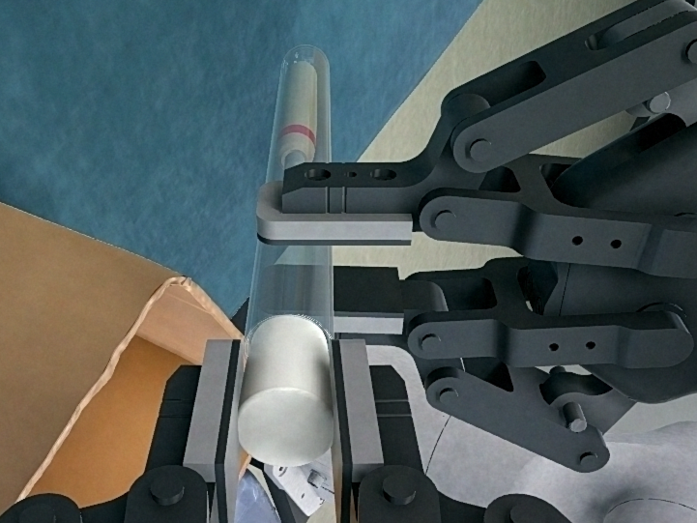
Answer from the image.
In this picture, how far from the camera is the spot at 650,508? Roughly 24.8 in.
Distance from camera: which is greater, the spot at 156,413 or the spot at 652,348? The spot at 156,413.
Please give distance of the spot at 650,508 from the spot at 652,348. Roughly 19.0 in.
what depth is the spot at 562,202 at Roughly 7.9 in.
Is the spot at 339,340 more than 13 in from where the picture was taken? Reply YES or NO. NO.
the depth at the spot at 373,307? Roughly 8.2 in.
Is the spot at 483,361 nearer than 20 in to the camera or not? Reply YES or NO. YES.
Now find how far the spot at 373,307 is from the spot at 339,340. Roughly 2.0 in.
